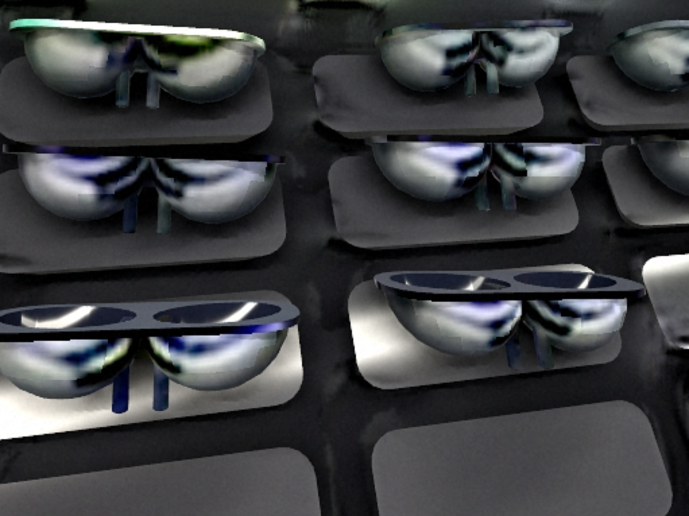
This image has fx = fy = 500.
the silvery double cup at [196, 76] camera distance:
108 millimetres
pixel [535, 30] camera distance:
126 millimetres
pixel [166, 276] camera distance:
110 millimetres
pixel [549, 127] camera distance:
143 millimetres
